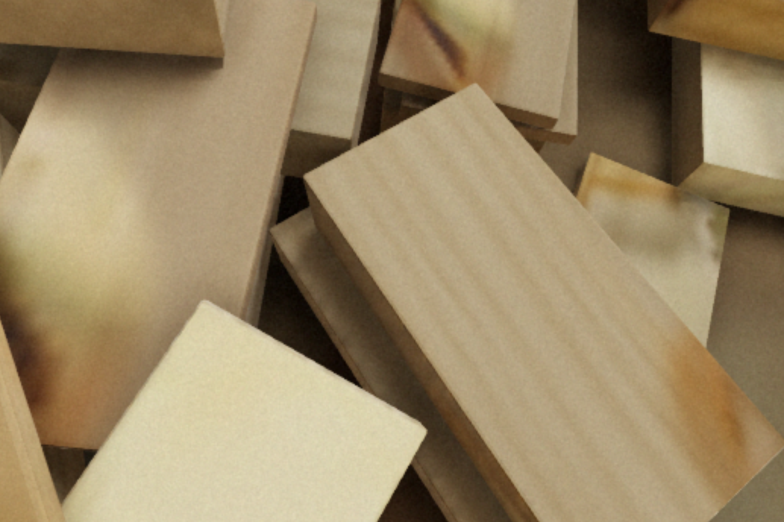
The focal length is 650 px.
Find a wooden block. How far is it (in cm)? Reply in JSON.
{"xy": [643, 439], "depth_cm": 11.9}
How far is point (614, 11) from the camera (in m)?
0.242
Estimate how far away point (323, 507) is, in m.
0.107
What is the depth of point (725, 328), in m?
0.192
